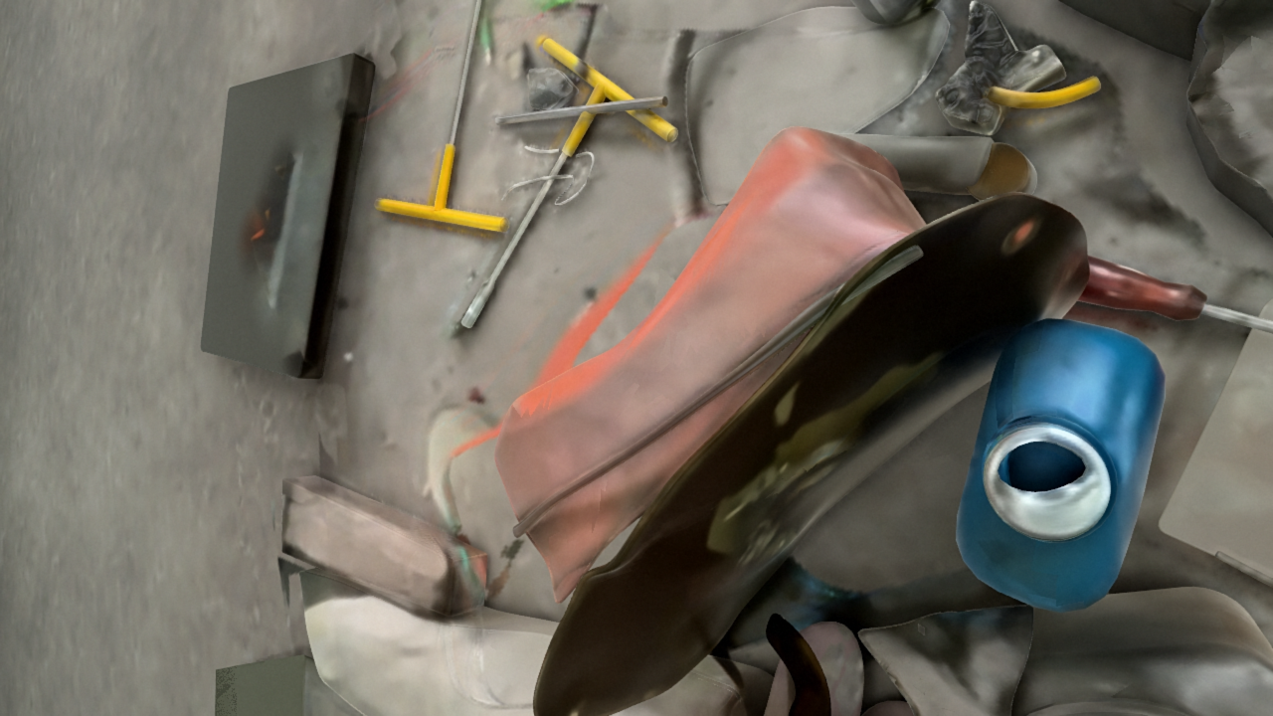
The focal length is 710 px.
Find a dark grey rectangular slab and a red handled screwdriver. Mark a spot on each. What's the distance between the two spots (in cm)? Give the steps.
Dark grey rectangular slab: pixel (287, 226), depth ≈ 86.5 cm
Red handled screwdriver: pixel (1123, 293), depth ≈ 39.1 cm
Gap in the image plane ≈ 70.8 cm
Depth gap = 86.5 - 39.1 = 47.4 cm
Total distance = sqrt(gap in the image plane^2 + depth gap^2) = sqrt(70.8^2 + 47.4^2) = 85.2 cm
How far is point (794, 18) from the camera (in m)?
0.525
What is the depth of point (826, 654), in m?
0.463
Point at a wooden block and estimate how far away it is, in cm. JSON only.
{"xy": [322, 540], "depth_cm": 76.6}
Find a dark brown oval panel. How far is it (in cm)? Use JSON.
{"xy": [662, 422], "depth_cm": 32.1}
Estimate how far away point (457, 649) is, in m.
0.611
